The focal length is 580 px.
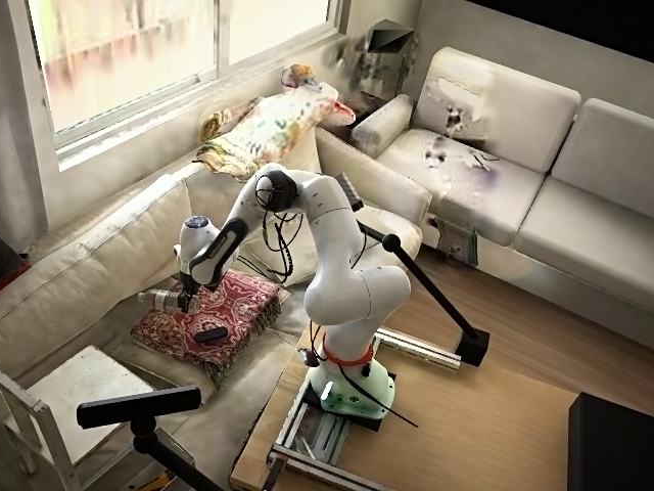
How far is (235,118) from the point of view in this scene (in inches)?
98.00

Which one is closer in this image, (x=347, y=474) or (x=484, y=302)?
(x=347, y=474)

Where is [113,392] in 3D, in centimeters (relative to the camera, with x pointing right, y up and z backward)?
(-57.4, -39.6, -157.7)

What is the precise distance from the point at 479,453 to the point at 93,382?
1052mm

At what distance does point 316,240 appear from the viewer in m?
1.335

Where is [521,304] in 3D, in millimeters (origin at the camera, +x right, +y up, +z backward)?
(1021, -308, -3001)

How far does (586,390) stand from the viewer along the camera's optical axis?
2.637 metres

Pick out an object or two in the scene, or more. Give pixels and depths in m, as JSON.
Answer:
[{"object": "beige cushion", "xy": [177, 374], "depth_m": 1.889}, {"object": "clear plastic water bottle", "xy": [160, 300], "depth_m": 1.894}, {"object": "floral blanket", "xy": [269, 135], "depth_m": 2.428}, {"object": "red patterned throw blanket", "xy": [254, 302], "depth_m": 2.064}]

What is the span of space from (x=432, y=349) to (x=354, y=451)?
0.395m

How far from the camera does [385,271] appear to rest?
51.29 inches

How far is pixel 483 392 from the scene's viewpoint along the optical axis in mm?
1635

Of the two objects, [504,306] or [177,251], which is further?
[504,306]

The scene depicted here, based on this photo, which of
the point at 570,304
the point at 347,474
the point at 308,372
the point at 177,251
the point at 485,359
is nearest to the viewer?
the point at 347,474

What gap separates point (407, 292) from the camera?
131.0 centimetres

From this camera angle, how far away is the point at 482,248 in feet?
9.787

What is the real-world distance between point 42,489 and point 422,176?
2154 mm

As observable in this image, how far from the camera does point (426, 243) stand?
3.158 metres

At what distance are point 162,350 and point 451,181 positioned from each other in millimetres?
1755
